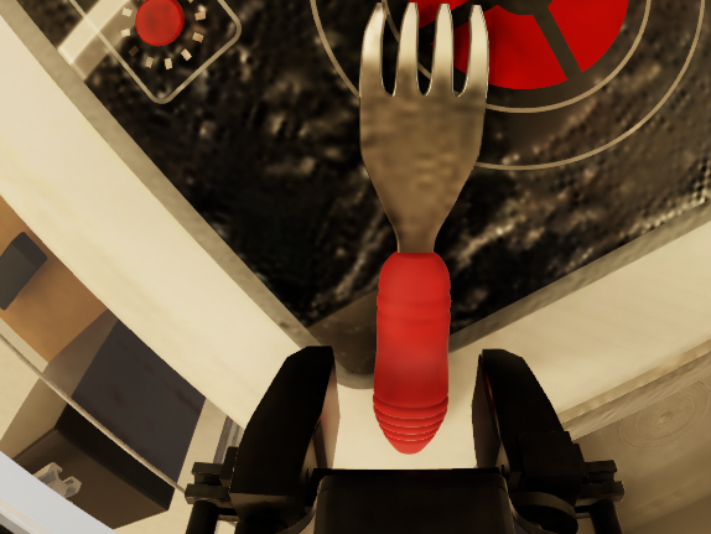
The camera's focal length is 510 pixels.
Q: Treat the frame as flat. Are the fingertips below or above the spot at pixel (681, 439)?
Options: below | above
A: above
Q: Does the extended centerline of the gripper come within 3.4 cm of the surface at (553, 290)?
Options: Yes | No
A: No
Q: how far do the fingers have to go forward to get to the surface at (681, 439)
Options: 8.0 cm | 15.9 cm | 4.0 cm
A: 8.0 cm
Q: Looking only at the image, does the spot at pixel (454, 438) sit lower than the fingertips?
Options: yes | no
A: yes
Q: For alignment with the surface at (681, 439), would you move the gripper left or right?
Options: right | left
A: right
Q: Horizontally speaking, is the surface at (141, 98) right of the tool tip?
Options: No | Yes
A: No
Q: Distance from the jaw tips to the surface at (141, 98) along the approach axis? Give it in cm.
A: 0.8 cm.
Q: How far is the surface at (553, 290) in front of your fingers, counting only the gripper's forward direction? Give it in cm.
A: 0.9 cm.
